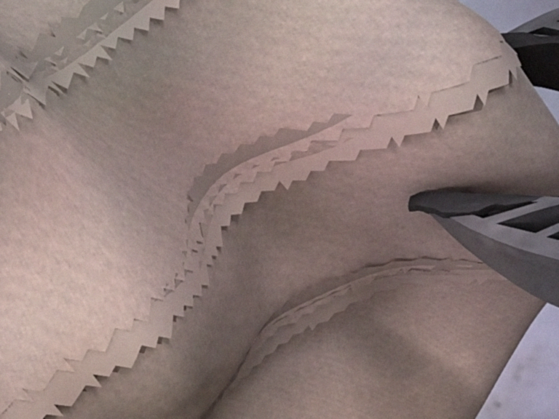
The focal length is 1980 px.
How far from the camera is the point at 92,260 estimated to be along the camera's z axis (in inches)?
18.39

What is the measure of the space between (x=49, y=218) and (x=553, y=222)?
127 millimetres

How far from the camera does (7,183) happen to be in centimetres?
46.3

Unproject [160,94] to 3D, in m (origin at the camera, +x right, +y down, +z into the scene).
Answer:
(-0.029, -0.028, 0.487)

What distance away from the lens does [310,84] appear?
49.8cm

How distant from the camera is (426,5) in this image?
0.49 meters

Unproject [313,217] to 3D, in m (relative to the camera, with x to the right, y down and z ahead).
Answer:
(0.009, 0.002, 0.526)

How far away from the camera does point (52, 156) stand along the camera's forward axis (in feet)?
1.51

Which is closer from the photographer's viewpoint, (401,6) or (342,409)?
(401,6)

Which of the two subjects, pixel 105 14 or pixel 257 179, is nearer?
pixel 105 14

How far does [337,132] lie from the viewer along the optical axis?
1.645ft

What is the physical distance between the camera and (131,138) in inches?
18.99

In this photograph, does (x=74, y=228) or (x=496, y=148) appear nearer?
(x=74, y=228)

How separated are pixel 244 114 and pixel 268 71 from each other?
0.042ft

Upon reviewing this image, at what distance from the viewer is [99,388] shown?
1.549 feet

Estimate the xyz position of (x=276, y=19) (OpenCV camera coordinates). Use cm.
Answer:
(-0.1, -4.7, 49.3)

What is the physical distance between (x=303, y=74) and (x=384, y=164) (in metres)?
0.03

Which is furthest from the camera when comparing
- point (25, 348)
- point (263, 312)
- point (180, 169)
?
point (263, 312)

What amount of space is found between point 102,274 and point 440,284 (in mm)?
121

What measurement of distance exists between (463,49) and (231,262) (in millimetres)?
81

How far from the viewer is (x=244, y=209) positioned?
0.52 metres

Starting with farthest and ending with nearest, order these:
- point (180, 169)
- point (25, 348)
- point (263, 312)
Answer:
point (263, 312) > point (180, 169) > point (25, 348)

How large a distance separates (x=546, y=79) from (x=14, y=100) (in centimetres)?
15.6
